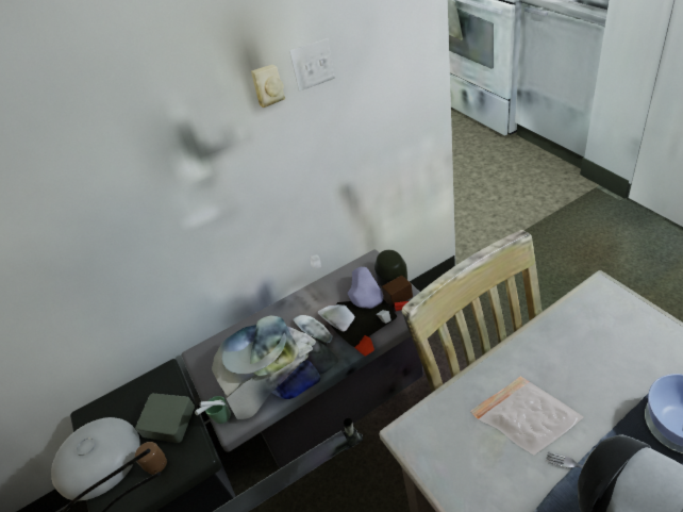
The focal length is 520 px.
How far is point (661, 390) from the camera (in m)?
1.113
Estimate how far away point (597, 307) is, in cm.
135.6
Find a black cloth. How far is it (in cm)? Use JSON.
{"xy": [364, 320], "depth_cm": 176.2}
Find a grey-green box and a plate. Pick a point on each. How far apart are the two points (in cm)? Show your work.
Grey-green box: at (172, 418), depth ≈ 150.2 cm
Plate: at (243, 359), depth ≈ 154.7 cm
Difference in the image plane ≈ 24.6 cm
Depth difference = 154.7 - 150.2 = 4.5 cm
Total distance = √(difference in the image plane² + depth difference²) = √(24.6² + 4.5²) = 25.0 cm
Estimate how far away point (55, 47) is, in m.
1.159
